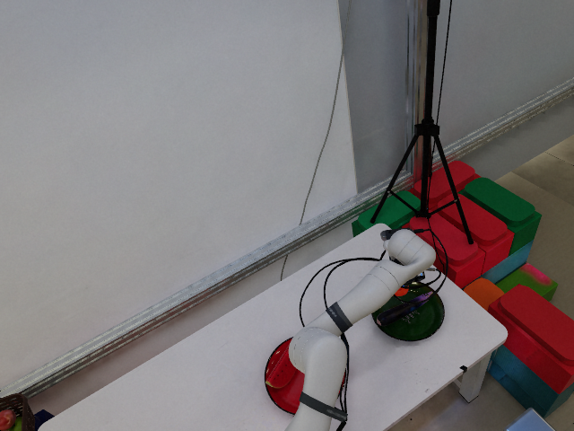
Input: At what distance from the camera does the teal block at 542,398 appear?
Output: 1.42 m.
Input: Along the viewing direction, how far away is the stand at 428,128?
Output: 1.39 m.
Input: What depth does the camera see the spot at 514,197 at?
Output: 1.69 m.
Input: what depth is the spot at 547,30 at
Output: 1.86 m.
